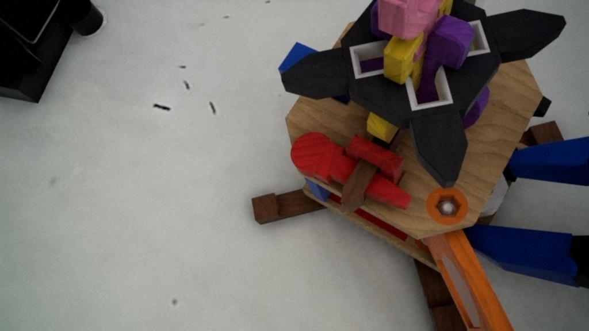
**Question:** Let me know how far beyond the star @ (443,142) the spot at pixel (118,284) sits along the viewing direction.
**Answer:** ~14.5 centimeters

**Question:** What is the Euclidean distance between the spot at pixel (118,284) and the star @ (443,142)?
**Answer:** ~22.3 centimeters

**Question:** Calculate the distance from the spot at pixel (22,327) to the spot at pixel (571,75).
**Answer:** ~36.6 centimeters

